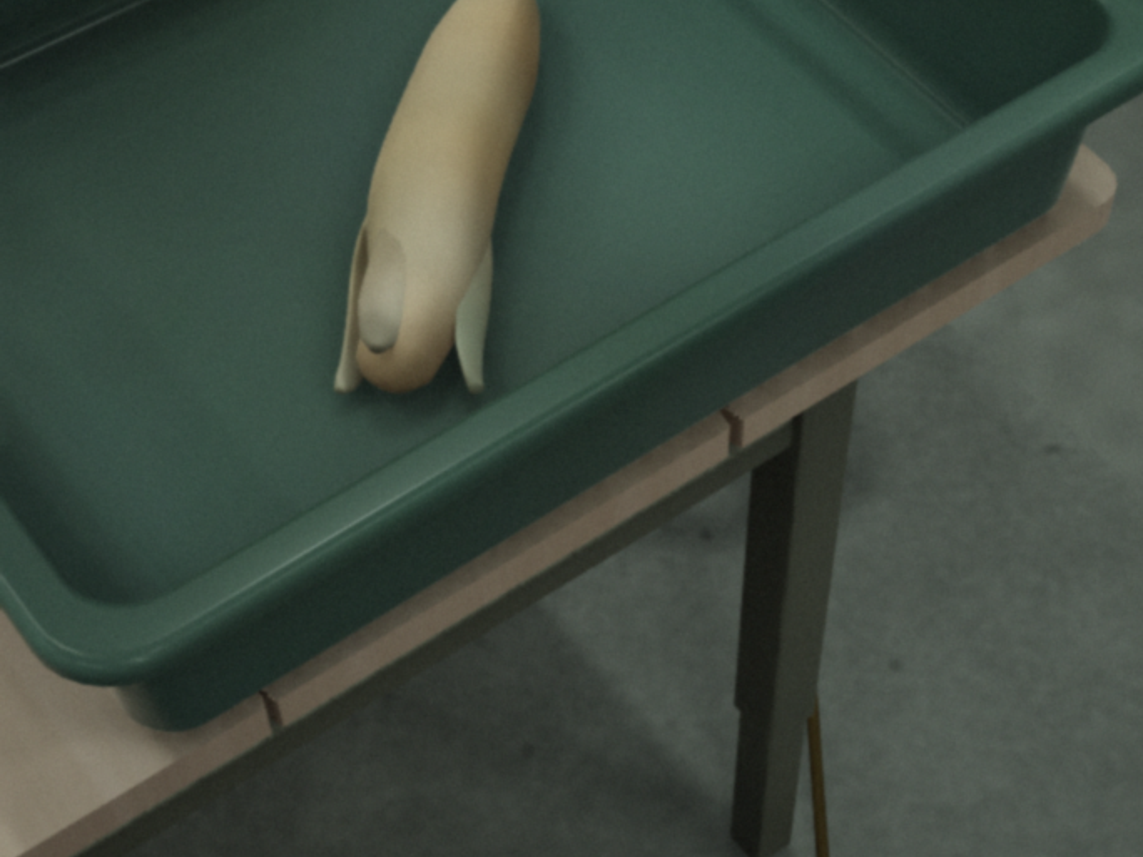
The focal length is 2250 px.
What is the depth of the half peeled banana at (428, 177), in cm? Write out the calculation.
Real size ≈ 3.6 cm
Endpoints: (374, 168), (501, 189)
Apparent size = √((501 - 374)² + (189 - 168)²) = 129 px
Distance from the camera = focal length × real size / apparent size = 2250 × 3.6 / 129 = 62.8 cm
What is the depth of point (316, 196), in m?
0.655
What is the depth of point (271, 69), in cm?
68.5
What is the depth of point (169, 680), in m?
0.524
